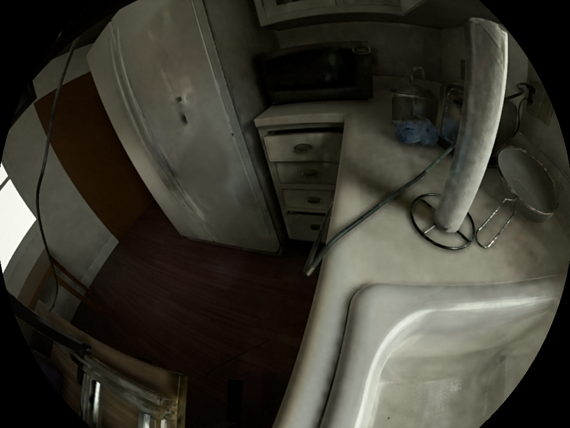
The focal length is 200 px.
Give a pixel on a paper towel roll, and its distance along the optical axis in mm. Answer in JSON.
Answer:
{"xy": [480, 137], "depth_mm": 132}

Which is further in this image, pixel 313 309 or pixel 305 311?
pixel 305 311

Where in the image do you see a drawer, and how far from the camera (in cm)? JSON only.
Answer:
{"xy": [294, 200], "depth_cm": 110.3}

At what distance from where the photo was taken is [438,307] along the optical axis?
155 millimetres

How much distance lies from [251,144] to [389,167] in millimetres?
645

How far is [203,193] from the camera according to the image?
103.9 cm

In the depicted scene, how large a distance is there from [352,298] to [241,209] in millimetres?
893

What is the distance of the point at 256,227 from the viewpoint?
3.664 feet

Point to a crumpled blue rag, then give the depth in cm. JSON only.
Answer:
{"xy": [411, 130], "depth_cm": 40.2}

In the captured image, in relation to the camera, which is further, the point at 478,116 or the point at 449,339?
the point at 449,339

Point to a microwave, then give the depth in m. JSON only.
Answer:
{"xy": [335, 82], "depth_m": 0.763}

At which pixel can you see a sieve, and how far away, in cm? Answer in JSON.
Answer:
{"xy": [509, 187], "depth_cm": 20.1}

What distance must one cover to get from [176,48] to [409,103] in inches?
32.62

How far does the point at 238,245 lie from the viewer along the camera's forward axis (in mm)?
1335

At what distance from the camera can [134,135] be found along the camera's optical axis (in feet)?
2.823

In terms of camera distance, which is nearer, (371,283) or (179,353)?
(371,283)

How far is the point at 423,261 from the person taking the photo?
215 mm

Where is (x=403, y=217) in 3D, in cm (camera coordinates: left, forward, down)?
(-18.7, 27.4, 0.6)

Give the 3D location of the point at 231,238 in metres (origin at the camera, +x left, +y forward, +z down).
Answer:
(0.362, 1.300, 0.167)

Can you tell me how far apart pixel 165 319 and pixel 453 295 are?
1583 mm

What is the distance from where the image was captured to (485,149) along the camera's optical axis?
13.5 cm

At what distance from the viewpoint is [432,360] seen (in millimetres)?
215
